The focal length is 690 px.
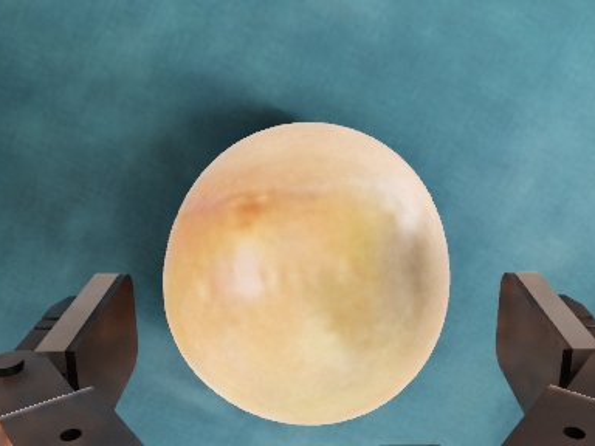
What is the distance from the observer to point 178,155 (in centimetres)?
20.6

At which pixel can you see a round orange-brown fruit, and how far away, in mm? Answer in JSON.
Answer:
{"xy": [315, 229], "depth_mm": 150}

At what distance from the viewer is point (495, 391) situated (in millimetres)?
229

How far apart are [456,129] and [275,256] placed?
3.24 inches

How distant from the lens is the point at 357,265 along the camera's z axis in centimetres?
15.1

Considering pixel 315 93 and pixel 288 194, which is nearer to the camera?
pixel 288 194

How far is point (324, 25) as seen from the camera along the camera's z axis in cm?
19.5

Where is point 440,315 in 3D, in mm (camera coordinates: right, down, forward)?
(36, 23, 170)

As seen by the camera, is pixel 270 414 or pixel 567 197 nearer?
pixel 270 414

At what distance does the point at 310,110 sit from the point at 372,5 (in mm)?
34

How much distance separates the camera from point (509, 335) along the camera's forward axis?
14.3cm

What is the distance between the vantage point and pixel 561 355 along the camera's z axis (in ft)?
0.37

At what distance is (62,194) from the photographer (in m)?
0.21

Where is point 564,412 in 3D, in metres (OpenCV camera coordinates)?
(0.033, 0.023, 0.084)

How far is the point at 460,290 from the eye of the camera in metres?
0.22

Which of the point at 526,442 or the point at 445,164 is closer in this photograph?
the point at 526,442

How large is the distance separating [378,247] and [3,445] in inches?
3.52

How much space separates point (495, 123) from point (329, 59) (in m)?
0.05
